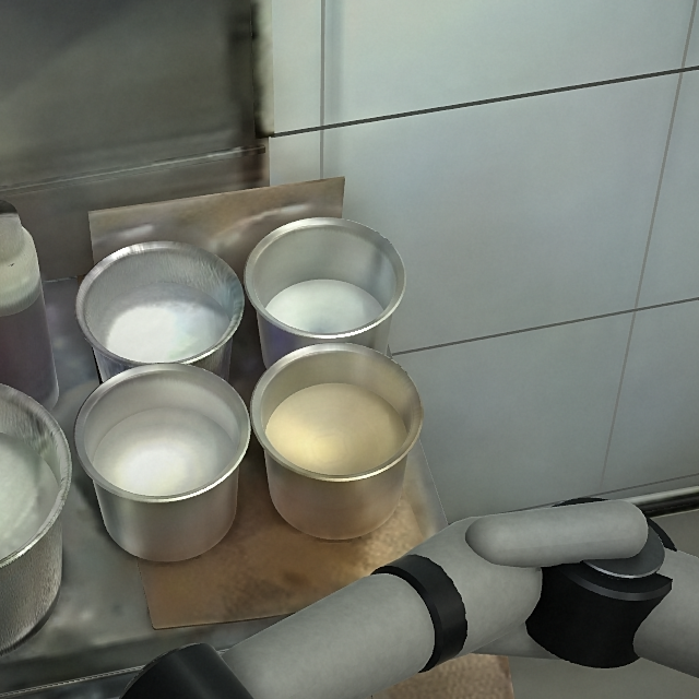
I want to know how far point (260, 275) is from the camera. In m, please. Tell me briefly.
Point (260, 275) has a depth from the camera of 1.46 m.

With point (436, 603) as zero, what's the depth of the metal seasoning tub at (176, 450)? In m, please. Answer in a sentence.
Along the viewing axis, the metal seasoning tub at (176, 450) lies beyond point (436, 603) by 0.33 m.

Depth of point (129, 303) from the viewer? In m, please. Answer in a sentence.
From the viewpoint of this photo, point (129, 303) is 1.46 m away.

